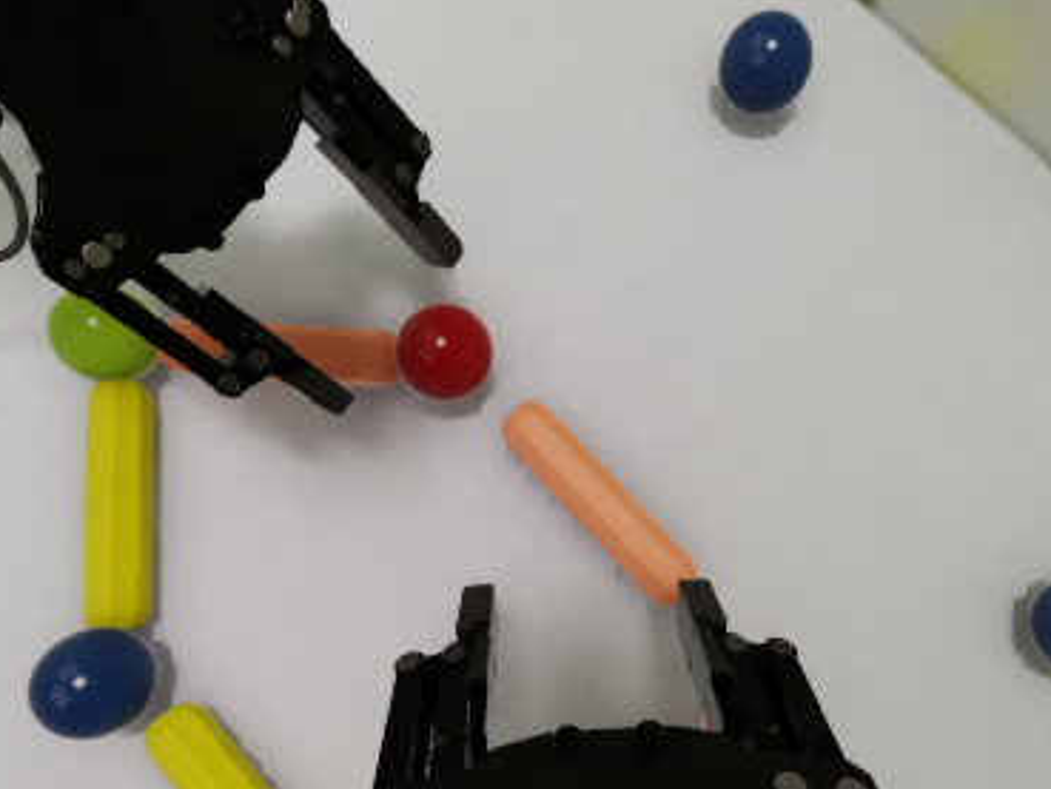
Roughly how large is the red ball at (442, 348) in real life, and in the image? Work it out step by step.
Real span ≈ 3.2 cm
Edges: (442, 301), (442, 401)
Span in the image = 401 - 301 = 100 px
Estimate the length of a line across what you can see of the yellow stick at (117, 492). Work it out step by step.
Real span ≈ 8.2 cm
Edges: (114, 626), (121, 379)
Span in the image = √((121 - 114)² + (626 - 379)²) = 247 px
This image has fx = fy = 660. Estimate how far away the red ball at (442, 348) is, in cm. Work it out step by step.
Depth = focal length · real span / span in the image = 660 · 3.2 / 100 = 21.1 cm
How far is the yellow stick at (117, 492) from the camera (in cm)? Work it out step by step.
Depth = focal length · real span / span in the image = 660 · 8.2 / 247 = 21.9 cm
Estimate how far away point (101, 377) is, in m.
0.220
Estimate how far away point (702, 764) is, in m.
0.120
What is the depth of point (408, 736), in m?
0.131
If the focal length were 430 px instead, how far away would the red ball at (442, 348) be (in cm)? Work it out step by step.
Depth = focal length · real span / span in the image = 430 · 3.2 / 100 = 13.8 cm
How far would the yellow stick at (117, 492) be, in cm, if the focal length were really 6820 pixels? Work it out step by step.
Depth = focal length · real span / span in the image = 6820 · 8.2 / 247 = 226.4 cm
